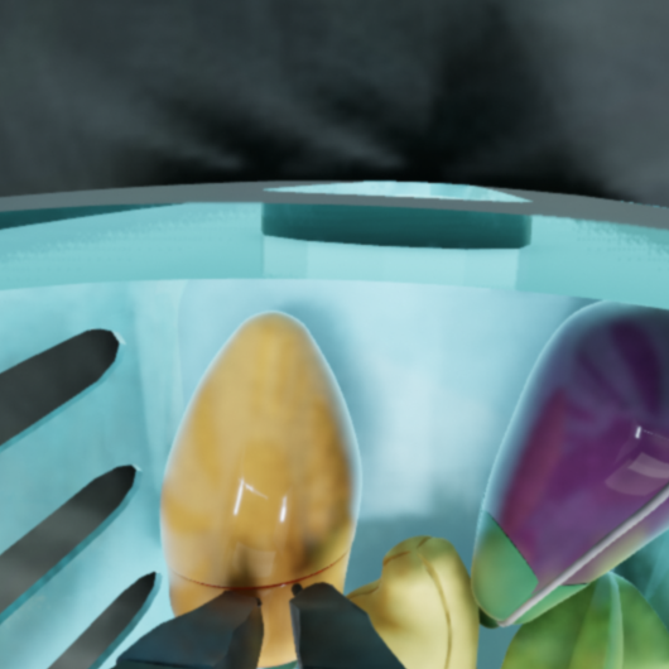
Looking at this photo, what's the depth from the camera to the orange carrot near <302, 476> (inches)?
roughly 3.9 in
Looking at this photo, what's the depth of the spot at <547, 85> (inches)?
roughly 4.0 in
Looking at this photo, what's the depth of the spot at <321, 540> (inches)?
roughly 4.1 in
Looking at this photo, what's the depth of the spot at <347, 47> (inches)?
roughly 4.1 in
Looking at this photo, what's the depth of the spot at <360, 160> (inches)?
roughly 4.4 in
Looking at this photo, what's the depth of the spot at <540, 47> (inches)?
roughly 3.9 in
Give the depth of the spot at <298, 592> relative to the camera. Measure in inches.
roughly 3.9 in
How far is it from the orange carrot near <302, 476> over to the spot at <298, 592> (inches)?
roughly 0.8 in
